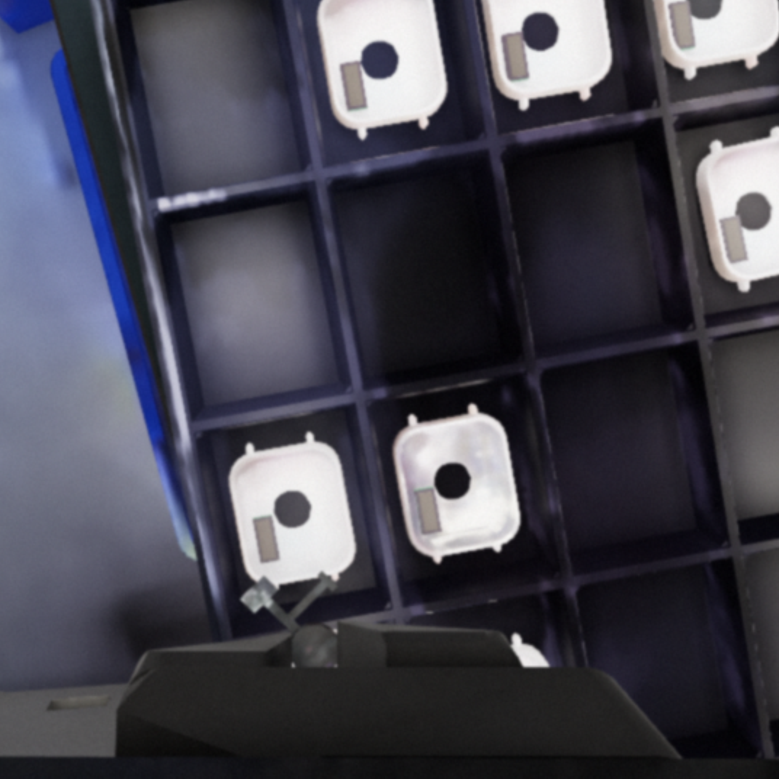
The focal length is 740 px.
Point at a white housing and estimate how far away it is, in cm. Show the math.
Location: (459, 525)
Edges: (444, 418), (468, 550)
Span in the image = √((468 − 444)² + (550 − 418)²) = 134 px
True span ≈ 4.6 cm
Distance from the camera = focal length × true span / span in the image = 740 × 4.6 / 134 = 25.4 cm
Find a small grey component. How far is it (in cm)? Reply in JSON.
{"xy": [319, 646], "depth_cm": 17.9}
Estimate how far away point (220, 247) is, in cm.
25.6
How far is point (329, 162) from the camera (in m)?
0.256
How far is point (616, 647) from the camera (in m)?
0.264
